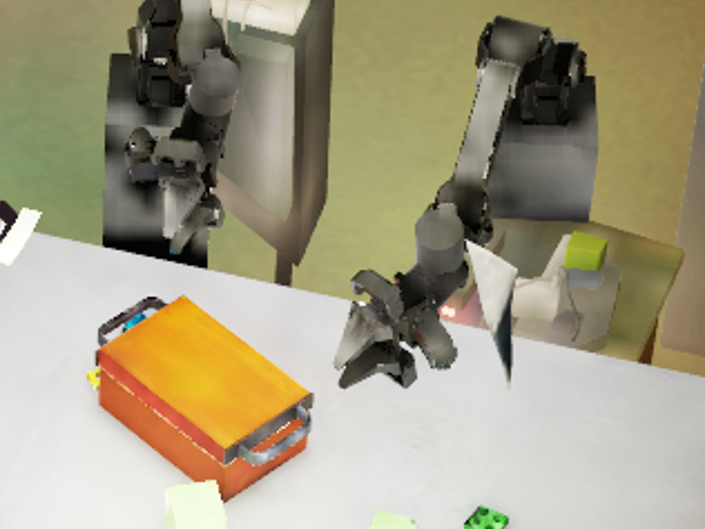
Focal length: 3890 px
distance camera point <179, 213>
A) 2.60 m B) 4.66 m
B
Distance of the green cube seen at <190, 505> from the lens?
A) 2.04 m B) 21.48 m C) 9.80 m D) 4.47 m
D
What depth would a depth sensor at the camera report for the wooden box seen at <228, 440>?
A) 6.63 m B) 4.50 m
B
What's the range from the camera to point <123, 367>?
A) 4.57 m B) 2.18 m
A
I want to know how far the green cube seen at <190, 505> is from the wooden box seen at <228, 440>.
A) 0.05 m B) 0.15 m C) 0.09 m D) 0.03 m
C
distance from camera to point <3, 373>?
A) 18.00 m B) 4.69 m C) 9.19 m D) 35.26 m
B
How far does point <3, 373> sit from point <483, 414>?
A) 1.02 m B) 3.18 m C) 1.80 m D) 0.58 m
D
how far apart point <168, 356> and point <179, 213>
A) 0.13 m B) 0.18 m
B
